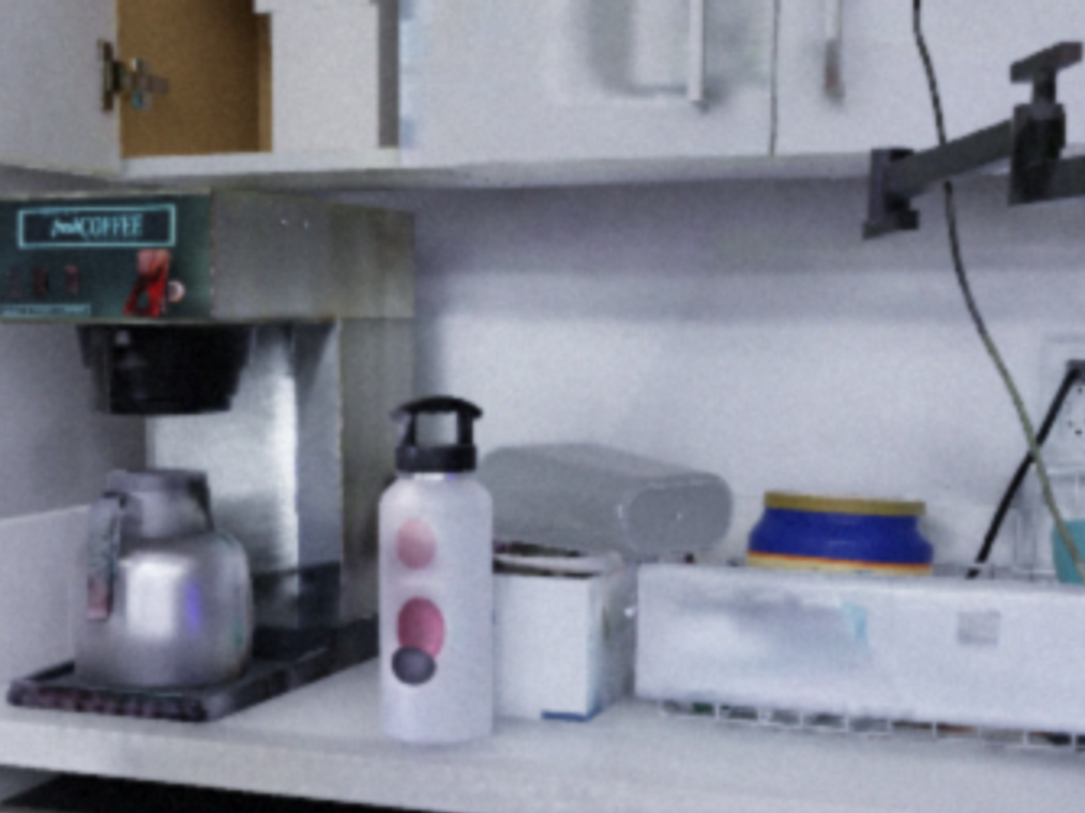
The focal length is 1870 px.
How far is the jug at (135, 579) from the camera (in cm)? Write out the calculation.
Physical span ≈ 15.6 cm
Endpoints: (71, 579), (249, 579)
Apparent span = 249 − 71 = 178 px
Distance = focal length × physical span ÷ apparent span = 1870 × 15.6 ÷ 178 = 163.9 cm
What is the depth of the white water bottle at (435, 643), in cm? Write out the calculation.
Physical span ≈ 21.4 cm
Endpoints: (435, 472), (435, 744)
Apparent span = 744 − 472 = 272 px
Distance = focal length × physical span ÷ apparent span = 1870 × 21.4 ÷ 272 = 147.1 cm
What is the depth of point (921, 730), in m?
1.543
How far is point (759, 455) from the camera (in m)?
1.935
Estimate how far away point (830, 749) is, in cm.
147.6
